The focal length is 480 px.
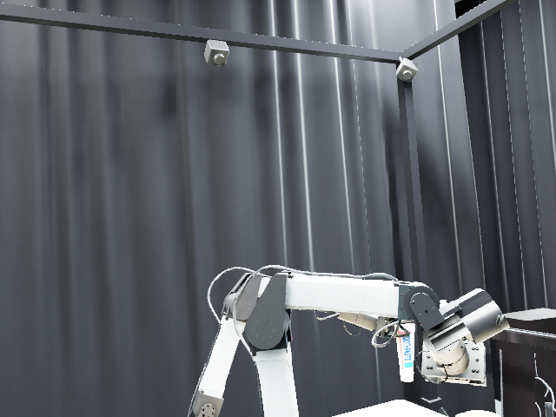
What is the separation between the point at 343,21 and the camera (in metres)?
2.513

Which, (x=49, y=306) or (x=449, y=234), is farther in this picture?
(x=449, y=234)

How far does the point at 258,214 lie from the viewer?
7.473ft

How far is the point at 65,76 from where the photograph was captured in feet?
6.924

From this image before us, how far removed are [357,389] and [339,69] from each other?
1637mm

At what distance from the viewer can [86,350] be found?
2.082 metres

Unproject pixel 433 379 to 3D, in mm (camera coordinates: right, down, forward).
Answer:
(275, 303, 842)

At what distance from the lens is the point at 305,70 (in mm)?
2449

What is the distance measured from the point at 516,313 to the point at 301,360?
1.072m

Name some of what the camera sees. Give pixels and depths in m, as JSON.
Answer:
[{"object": "white toothpaste tube", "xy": [404, 348], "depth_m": 1.330}]

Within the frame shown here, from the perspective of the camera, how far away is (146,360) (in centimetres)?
213.0

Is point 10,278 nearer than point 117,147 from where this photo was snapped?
Yes

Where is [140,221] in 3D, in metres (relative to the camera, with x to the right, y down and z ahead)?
(-0.625, 0.057, 2.169)

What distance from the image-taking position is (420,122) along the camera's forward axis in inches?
99.42

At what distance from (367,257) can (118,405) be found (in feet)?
4.393

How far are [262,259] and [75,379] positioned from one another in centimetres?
95.6

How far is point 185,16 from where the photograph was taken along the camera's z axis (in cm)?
223.9

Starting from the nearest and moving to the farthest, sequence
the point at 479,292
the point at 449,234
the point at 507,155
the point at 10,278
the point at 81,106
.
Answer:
the point at 479,292 → the point at 10,278 → the point at 81,106 → the point at 449,234 → the point at 507,155
